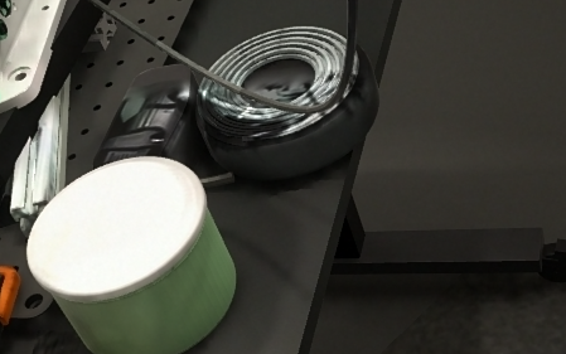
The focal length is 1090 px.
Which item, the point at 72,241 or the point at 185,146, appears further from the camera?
the point at 185,146

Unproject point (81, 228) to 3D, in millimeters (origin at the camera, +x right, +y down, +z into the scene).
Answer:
(-111, 29, 602)

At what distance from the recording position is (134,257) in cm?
57.3

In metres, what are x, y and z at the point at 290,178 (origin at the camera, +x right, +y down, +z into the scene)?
(0.005, 0.001, 0.685)

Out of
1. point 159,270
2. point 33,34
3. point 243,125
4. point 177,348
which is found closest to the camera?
point 159,270

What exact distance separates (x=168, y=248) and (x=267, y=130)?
0.128 meters

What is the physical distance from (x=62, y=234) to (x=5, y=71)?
18.4 cm

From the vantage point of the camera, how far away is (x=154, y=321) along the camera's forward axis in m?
0.584

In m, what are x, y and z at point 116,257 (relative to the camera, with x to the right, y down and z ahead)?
(-0.088, 0.043, 0.577)

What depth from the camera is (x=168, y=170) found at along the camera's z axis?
617 millimetres

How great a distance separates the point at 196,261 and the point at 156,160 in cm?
7.4

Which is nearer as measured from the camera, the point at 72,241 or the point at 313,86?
the point at 72,241

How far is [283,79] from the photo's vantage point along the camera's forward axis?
2.325 ft

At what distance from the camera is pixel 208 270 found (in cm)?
59.6

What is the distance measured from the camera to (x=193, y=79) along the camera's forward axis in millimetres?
734

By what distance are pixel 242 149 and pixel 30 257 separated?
0.494 feet

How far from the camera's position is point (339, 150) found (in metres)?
0.679

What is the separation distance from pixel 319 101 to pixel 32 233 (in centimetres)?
19.1

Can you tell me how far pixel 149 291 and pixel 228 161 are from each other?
0.477ft

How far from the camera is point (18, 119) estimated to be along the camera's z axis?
72.1 cm

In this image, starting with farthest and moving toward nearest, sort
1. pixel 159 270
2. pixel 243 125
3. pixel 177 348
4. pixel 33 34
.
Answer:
pixel 33 34, pixel 243 125, pixel 177 348, pixel 159 270

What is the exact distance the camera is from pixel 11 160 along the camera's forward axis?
0.712 metres

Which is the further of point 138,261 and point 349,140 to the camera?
point 349,140
